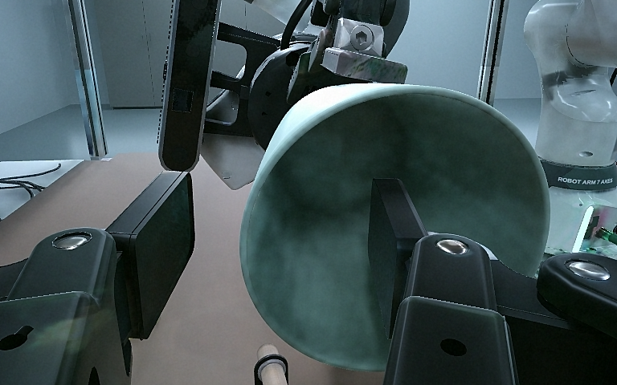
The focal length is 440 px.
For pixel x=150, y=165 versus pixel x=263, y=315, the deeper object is pixel x=150, y=165.
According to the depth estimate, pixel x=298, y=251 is 15.4 centimetres from the camera.
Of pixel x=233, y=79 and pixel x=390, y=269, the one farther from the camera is pixel x=233, y=79.
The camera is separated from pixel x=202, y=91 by 27.0 centimetres.
